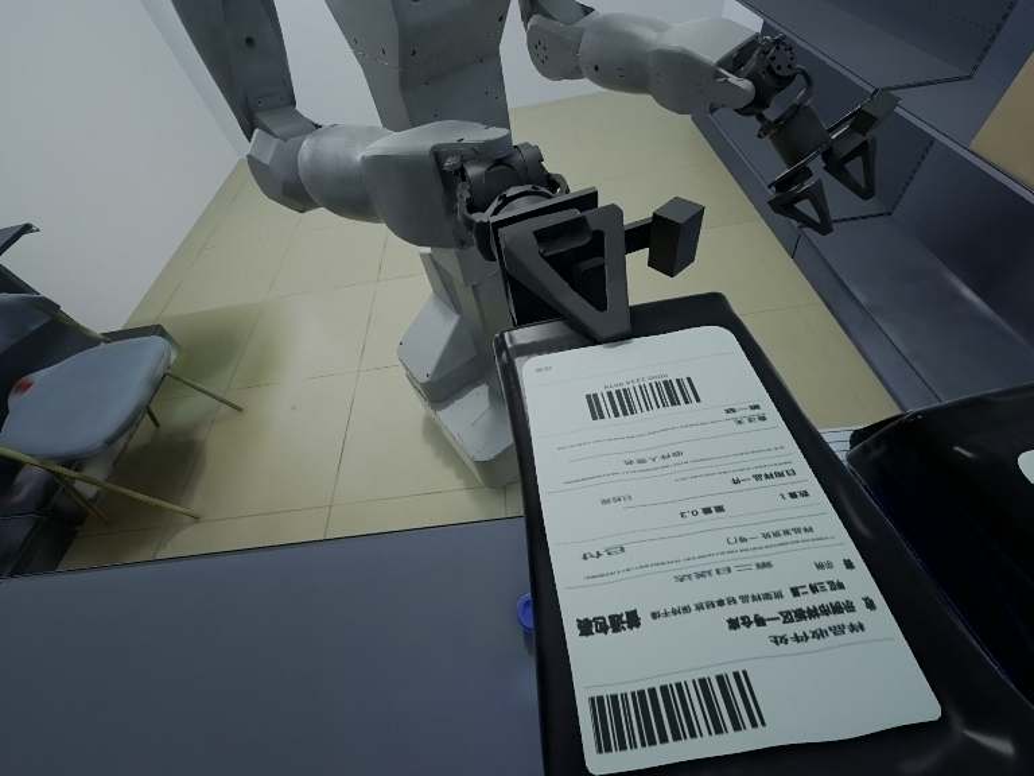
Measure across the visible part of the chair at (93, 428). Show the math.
Real size ≈ 51.0 cm
Opposite edges: (70, 494), (126, 339)
Size in the image = sqrt((126 - 70)^2 + (494 - 339)^2) = 165 px
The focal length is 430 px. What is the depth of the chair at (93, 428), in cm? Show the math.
Distance = focal length * real size / size in the image = 430 * 51.0 / 165 = 132.9 cm
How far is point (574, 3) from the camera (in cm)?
77.5
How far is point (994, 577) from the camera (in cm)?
16.2
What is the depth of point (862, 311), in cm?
148.0
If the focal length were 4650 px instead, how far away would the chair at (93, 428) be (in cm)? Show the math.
Distance = focal length * real size / size in the image = 4650 * 51.0 / 165 = 1437.3 cm
